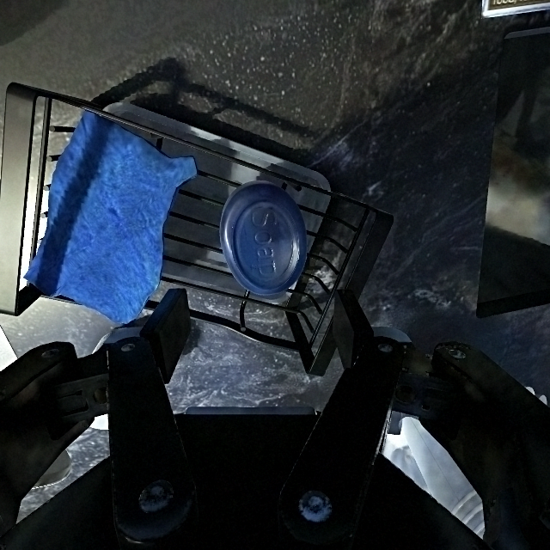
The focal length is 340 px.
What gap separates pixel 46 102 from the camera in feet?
0.55

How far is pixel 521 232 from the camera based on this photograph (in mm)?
473

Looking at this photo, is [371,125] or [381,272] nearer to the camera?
[371,125]

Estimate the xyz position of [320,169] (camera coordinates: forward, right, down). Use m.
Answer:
(0.256, 0.034, -0.080)

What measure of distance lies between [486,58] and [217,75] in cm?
19.3

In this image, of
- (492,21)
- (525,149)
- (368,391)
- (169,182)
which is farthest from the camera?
(525,149)

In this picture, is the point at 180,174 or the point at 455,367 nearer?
the point at 455,367

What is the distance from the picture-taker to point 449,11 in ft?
0.75

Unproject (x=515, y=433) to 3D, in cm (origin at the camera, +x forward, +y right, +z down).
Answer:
(6.9, 4.9, 3.2)

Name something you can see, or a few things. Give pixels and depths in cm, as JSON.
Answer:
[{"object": "blue cloth", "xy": [121, 265], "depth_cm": 19.1}, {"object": "black sponge holder", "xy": [9, 247], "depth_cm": 16.0}]

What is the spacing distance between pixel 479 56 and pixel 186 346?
1.047ft

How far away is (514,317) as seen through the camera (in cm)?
33.6

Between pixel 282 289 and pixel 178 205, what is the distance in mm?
100

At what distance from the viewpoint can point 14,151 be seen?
0.14m

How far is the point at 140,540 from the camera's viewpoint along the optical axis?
0.05 meters

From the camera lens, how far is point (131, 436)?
0.201 feet

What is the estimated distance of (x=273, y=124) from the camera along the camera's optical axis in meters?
0.24

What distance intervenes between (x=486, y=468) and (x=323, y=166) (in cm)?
21.8
